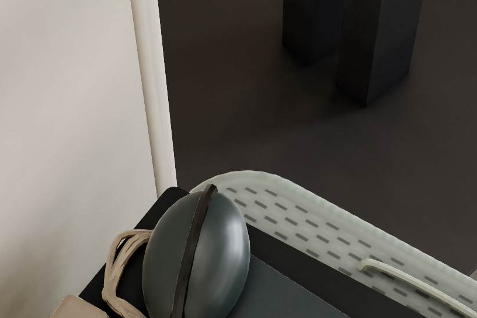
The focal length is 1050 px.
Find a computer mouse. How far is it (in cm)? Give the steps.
Location: (202, 233)
Edge pixels: (149, 239), (243, 286)
Apparent size = √((243 − 149)² + (286 − 239)²) = 105 px
True size ≈ 6.3 cm
Depth = focal length × true size ÷ apparent size = 1050 × 6.3 ÷ 105 = 63.0 cm
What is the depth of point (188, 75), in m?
1.336
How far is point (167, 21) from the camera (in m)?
1.392
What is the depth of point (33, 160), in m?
0.635
